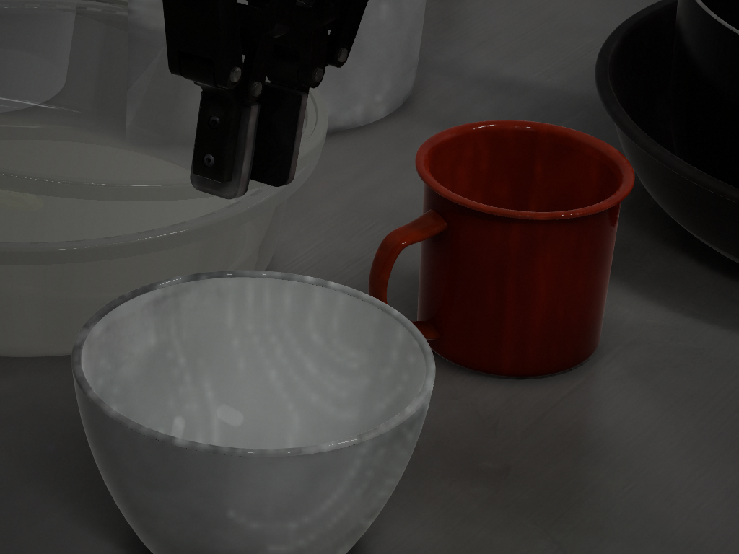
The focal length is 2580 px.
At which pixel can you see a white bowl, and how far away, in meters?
[267,466], 0.876 meters

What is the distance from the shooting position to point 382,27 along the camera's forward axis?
1268 mm

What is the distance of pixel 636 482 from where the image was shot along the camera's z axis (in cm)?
101.2

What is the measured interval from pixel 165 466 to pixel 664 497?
0.724 ft

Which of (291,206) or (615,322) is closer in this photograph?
(615,322)

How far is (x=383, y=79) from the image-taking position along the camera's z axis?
1.286 metres

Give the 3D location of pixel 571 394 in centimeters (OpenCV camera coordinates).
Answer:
(8.4, 4.9, 106.8)

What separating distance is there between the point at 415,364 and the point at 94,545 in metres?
0.136

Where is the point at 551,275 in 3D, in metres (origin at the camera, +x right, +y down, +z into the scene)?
(0.074, 0.000, 1.053)

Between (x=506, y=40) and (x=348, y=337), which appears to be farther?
(x=506, y=40)

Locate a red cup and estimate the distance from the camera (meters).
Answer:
(536, 197), 1.122 meters

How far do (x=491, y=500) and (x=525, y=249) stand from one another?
111 mm

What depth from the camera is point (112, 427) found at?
89.2 cm

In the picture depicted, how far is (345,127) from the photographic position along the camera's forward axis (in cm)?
128.1

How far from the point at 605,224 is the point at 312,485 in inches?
8.96

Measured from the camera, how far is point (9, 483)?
985mm

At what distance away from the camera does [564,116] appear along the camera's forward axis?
4.304 feet

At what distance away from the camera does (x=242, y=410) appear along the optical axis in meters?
0.995

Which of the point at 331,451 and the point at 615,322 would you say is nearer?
the point at 331,451
